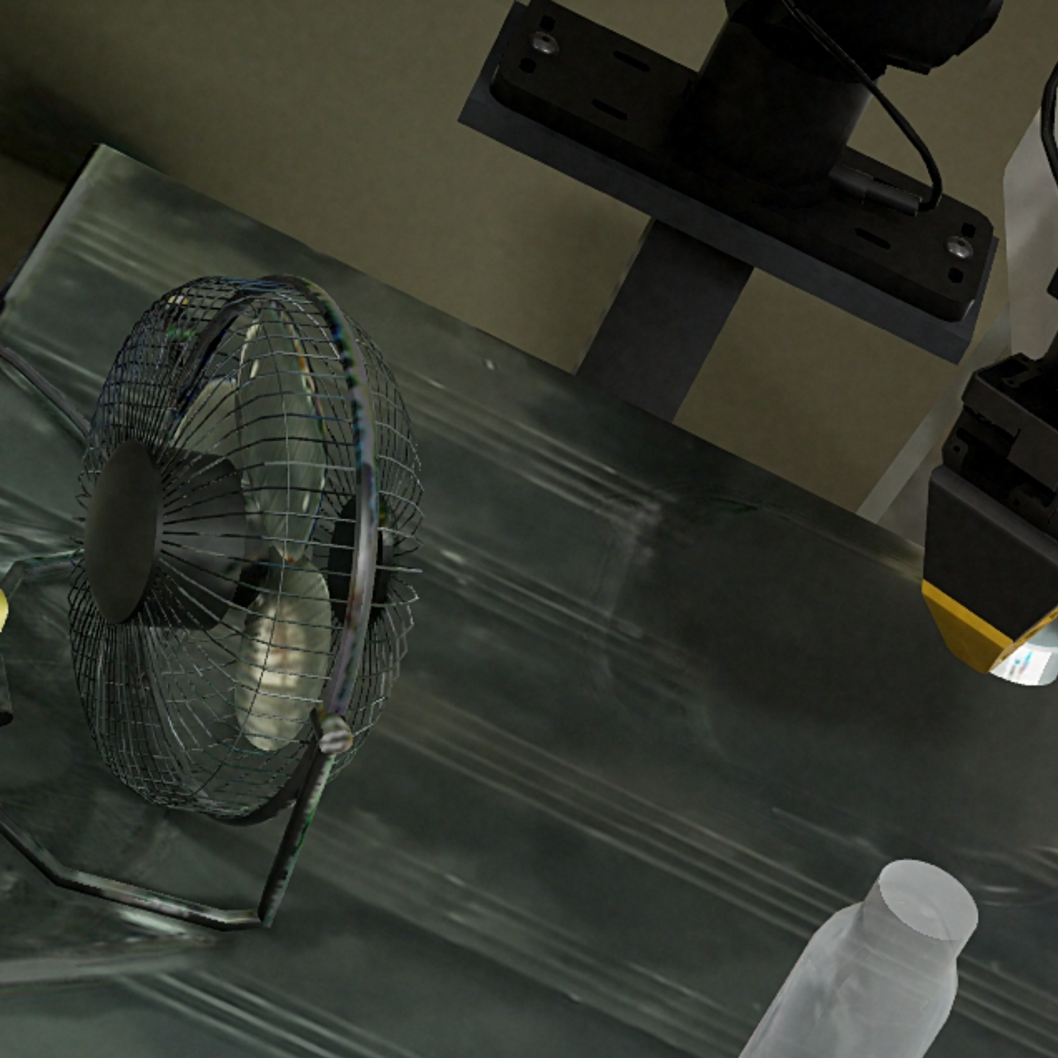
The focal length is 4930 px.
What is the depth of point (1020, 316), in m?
2.035
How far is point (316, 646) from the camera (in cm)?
143.0
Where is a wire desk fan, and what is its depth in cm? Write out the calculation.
Location: (148, 549)
Endpoints: (67, 889), (357, 323)
Size in the image = √((357 - 67)² + (889 - 323)²) = 636 px
Actual size ≈ 18.9 cm
Distance from the camera = focal length · actual size / size in the image = 4930 · 18.9 / 636 = 146.5 cm
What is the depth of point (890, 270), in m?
1.857
